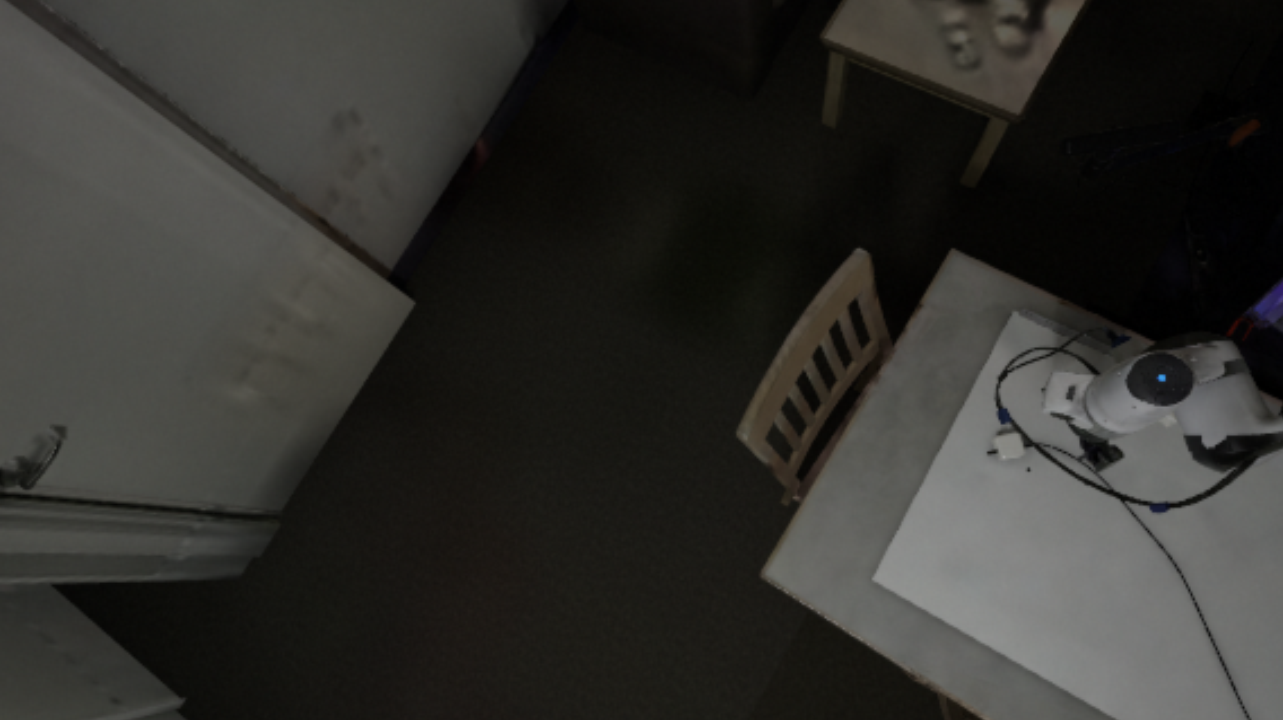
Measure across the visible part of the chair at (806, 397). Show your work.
Real span: about 42.6 cm
Endpoints: (765, 467), (874, 284)
Span in the image = sqrt((874 - 765)^2 + (467 - 284)^2) = 213 px
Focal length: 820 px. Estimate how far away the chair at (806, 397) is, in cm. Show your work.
Distance = focal length * real span / span in the image = 820 * 42.6 / 213 = 164.0 cm
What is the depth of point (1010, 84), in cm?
202.5
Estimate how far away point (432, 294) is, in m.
2.71
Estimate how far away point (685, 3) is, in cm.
228.5
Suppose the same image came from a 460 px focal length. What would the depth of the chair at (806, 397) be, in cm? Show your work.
Distance = focal length * real span / span in the image = 460 * 42.6 / 213 = 92.0 cm
